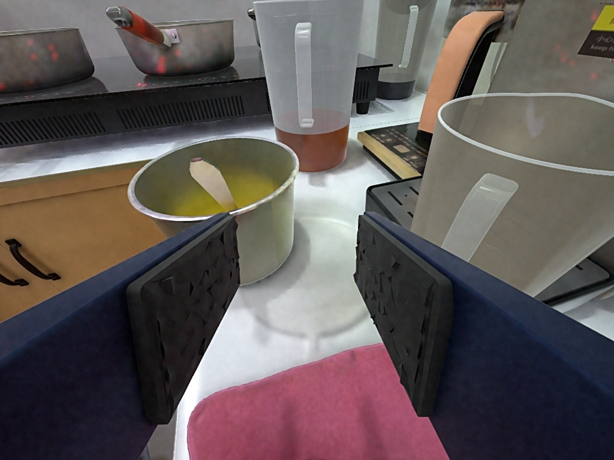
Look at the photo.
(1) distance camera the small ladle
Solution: 11.2 cm
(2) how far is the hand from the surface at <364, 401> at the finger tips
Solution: 14.0 cm
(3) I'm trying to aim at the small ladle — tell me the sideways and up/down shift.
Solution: left 4.5 cm, up 2.8 cm
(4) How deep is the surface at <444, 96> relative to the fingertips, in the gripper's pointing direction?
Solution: 22.3 cm
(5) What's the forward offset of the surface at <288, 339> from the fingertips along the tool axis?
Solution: 8.9 cm
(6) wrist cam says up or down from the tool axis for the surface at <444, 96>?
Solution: up
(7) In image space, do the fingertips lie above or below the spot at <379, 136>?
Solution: below
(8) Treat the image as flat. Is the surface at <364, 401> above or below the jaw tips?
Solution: below
